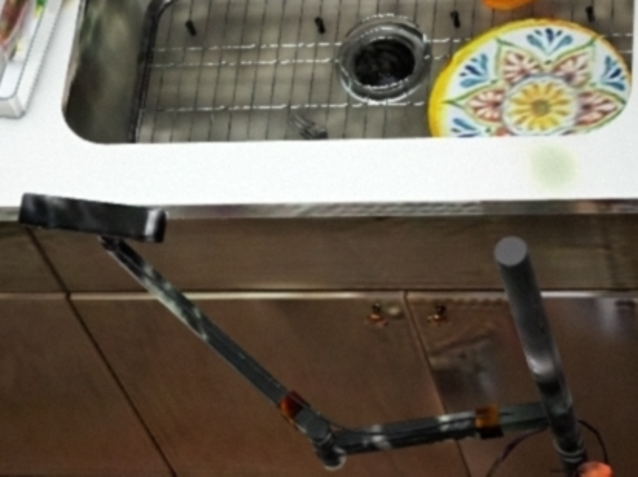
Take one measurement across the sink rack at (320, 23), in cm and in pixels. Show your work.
Actual size ~ 40.2 cm
Edges: (146, 65), (430, 60)
Size in the image = sqrt((430 - 146)**2 + (65 - 60)**2) = 284 px
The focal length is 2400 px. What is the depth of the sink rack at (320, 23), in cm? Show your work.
Distance from the camera = focal length * actual size / size in the image = 2400 * 40.2 / 284 = 339.7 cm
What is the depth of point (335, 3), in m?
3.38
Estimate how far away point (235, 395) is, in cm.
344.1
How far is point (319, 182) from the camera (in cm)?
293.6
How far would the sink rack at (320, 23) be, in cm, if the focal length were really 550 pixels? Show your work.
Distance from the camera = focal length * actual size / size in the image = 550 * 40.2 / 284 = 77.9 cm
